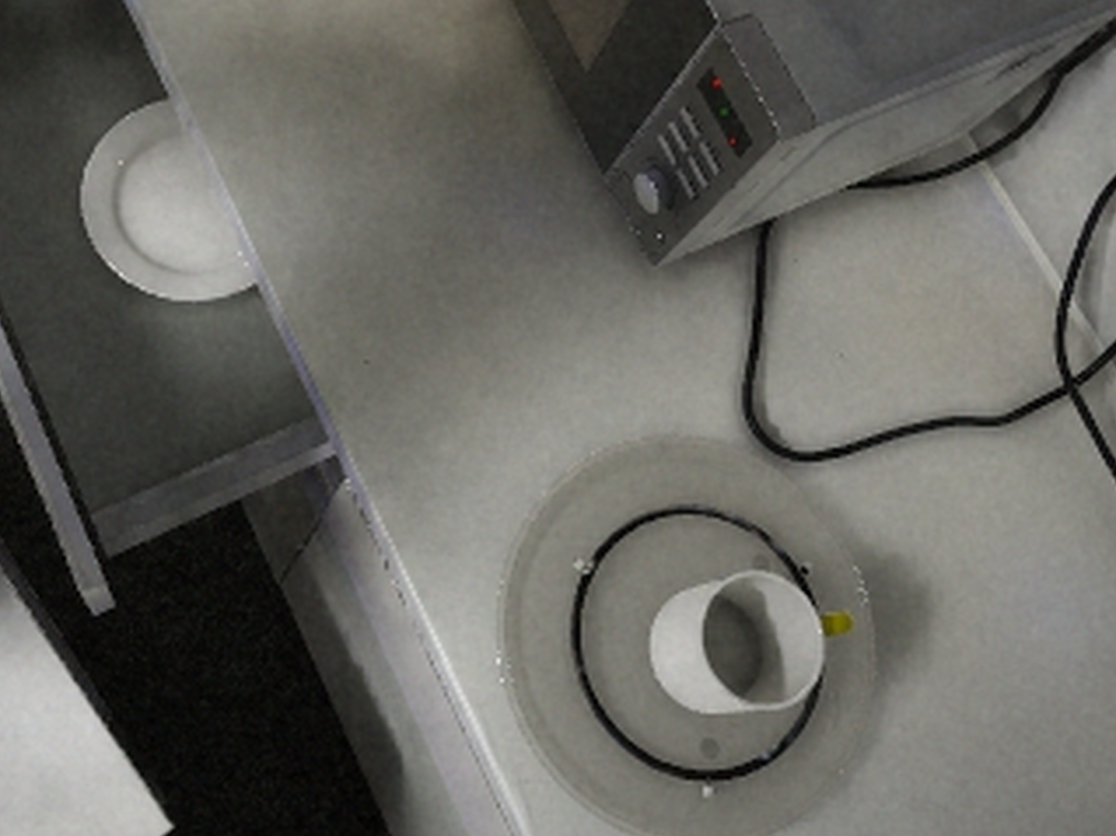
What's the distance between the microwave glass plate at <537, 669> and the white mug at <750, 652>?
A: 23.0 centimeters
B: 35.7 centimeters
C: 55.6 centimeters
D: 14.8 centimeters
D
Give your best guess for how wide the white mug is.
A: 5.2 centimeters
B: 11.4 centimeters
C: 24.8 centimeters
B
